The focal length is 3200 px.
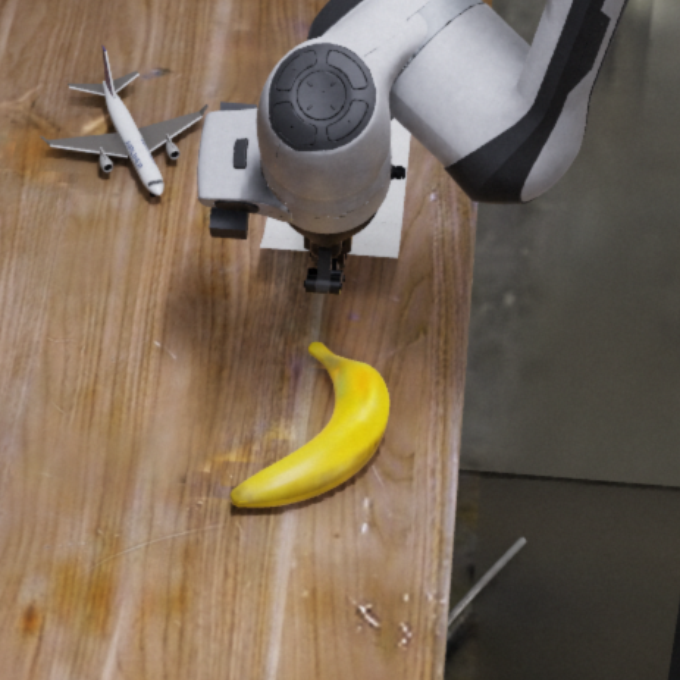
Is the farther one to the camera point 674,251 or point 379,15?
point 674,251

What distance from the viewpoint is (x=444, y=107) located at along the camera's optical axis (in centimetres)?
206.5

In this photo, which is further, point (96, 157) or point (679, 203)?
point (679, 203)

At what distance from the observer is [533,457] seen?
11.376 feet

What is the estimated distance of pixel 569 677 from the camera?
10.752ft

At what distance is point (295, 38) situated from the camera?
2615 mm

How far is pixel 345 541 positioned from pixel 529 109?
341mm

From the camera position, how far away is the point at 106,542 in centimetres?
217.5

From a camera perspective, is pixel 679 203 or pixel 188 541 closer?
pixel 188 541

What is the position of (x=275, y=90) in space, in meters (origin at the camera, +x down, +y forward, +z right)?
(-0.158, 2.034, -0.041)

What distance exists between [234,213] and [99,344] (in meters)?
0.19

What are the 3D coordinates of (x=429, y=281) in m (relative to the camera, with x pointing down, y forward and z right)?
(-0.044, 2.392, 0.067)

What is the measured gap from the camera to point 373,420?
87.78 inches

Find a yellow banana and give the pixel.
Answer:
(369, 389)

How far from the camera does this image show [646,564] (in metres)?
3.40

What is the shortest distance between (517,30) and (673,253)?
31.5 cm

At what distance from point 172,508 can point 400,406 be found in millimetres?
193

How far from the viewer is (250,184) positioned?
216.3 cm
